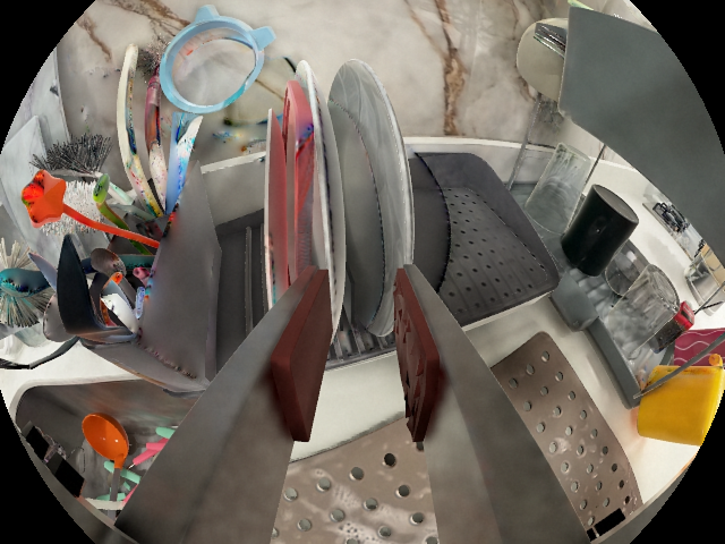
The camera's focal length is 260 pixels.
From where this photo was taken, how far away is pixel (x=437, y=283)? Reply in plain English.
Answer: The camera is 23.9 centimetres from pixel (x=437, y=283).
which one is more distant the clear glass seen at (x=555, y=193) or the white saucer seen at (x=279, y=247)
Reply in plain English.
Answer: That would be the clear glass.
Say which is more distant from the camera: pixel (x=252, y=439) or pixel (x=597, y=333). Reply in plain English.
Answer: Pixel (x=597, y=333) sits farther back.
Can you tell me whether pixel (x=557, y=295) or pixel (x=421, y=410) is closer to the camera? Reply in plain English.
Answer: Pixel (x=421, y=410) is closer.
